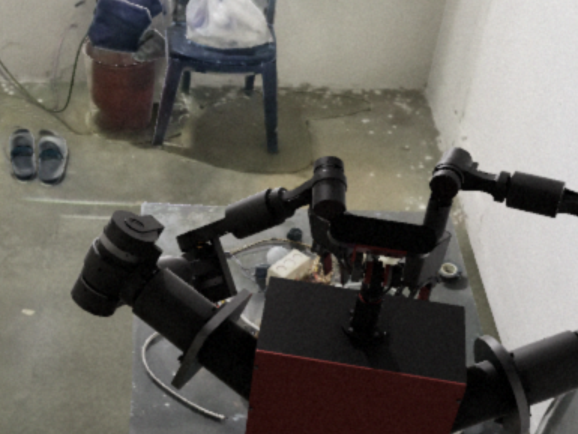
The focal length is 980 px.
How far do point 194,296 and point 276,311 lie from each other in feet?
0.48

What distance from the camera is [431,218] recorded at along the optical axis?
196.2cm

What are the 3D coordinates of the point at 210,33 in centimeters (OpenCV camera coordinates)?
(-29.7, -69.5, 374.1)

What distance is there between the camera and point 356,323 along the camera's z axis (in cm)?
149.0

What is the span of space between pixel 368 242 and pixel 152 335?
85.3 centimetres

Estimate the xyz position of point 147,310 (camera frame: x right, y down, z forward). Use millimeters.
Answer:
(-228, 150, 1567)

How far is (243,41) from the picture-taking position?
3760 mm

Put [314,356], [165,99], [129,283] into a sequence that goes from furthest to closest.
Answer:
[165,99], [129,283], [314,356]

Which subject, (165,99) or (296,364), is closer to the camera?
(296,364)

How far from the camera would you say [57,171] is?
148.84 inches

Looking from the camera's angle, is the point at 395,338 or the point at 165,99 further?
the point at 165,99

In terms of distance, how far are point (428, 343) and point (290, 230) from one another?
0.99 m

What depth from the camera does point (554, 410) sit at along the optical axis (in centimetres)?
267.5

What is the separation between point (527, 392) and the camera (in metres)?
1.53

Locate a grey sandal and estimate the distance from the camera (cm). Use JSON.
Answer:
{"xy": [54, 167], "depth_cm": 380.0}

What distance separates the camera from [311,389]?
4.895 ft

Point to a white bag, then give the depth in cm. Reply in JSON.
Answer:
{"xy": [207, 8], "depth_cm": 371.3}

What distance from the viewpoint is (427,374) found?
1.45m

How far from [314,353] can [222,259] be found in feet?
1.66
